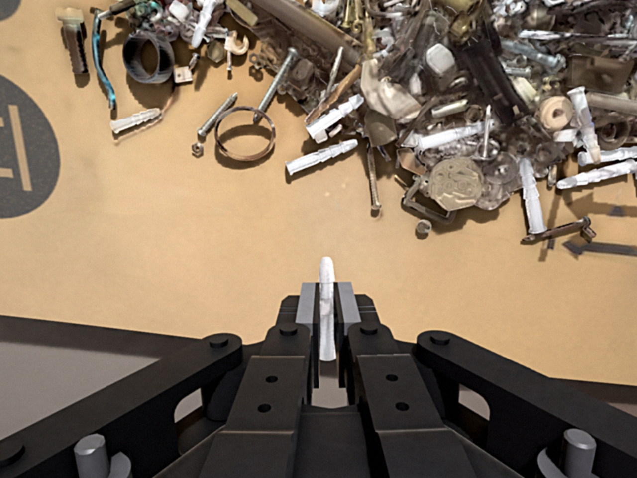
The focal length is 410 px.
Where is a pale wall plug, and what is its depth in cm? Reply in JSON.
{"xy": [584, 127], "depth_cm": 19.6}
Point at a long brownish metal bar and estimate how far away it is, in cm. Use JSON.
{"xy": [323, 28], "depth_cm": 18.9}
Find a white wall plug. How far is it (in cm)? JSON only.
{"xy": [439, 140], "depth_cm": 20.2}
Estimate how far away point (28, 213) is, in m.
0.223
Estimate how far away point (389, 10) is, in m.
0.192
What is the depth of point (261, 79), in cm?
20.9
